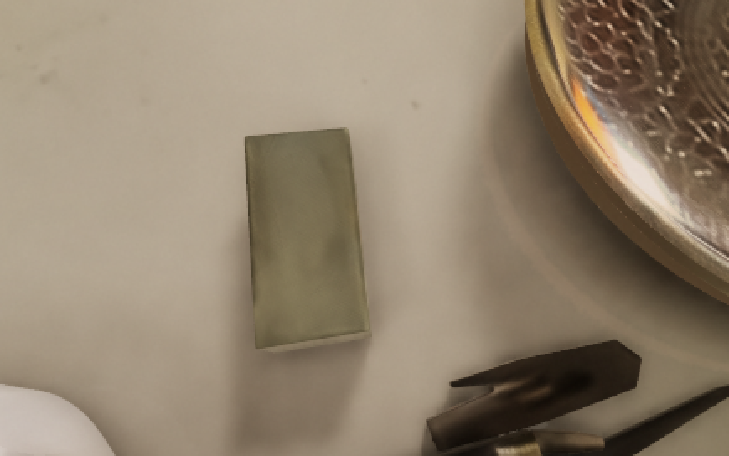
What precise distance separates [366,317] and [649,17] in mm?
222

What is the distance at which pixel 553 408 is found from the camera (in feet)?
0.537

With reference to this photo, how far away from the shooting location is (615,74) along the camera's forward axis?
20.5 cm

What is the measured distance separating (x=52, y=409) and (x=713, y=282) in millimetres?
300

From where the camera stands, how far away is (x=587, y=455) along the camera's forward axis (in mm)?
158

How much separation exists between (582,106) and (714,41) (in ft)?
0.319

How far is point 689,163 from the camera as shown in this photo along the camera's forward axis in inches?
7.26

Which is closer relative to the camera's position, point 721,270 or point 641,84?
point 721,270

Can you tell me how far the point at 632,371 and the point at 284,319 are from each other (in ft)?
0.543

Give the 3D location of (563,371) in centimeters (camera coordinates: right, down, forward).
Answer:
(9.6, 7.2, 17.0)

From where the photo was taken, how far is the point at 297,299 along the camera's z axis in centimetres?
17.0

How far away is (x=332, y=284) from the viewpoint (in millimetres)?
171

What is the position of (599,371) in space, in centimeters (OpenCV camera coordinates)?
(11.2, 7.2, 16.9)

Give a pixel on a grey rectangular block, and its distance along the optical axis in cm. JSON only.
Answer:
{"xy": [315, 243], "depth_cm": 18.0}

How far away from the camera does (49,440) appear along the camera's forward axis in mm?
151

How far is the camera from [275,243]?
0.593 ft

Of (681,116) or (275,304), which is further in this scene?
(681,116)
